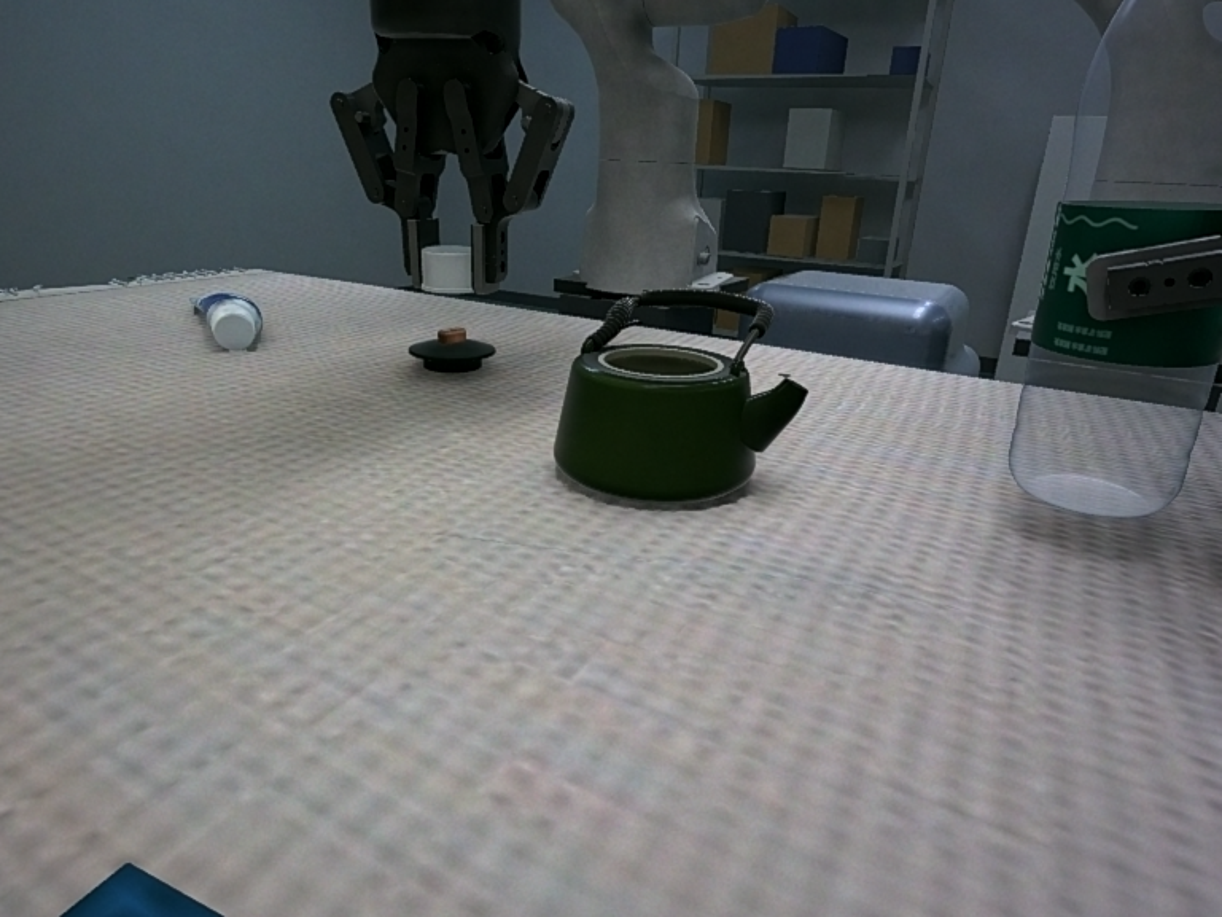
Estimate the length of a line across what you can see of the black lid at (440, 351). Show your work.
Physical size ~ 6.0 cm
Edge pixels: (409, 351), (496, 351)
Size in pixels = 496 - 409 = 87 px
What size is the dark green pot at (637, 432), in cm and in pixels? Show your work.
Physical size ~ 10.1 cm
Edge pixels: (569, 373), (790, 422)
Size in pixels = sqrt((790 - 569)**2 + (422 - 373)**2) = 226 px
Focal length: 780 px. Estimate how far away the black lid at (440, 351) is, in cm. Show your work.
Distance from the camera = focal length * physical size / size in pixels = 780 * 6.0 / 87 = 53.8 cm
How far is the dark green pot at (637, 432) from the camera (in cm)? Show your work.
Distance from the camera = focal length * physical size / size in pixels = 780 * 10.1 / 226 = 34.9 cm
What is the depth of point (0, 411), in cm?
42.4
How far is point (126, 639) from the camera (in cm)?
23.4
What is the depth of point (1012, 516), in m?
0.352
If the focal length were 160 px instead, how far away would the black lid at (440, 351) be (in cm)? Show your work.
Distance from the camera = focal length * physical size / size in pixels = 160 * 6.0 / 87 = 11.0 cm
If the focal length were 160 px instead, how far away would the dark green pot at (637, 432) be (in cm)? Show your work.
Distance from the camera = focal length * physical size / size in pixels = 160 * 10.1 / 226 = 7.2 cm
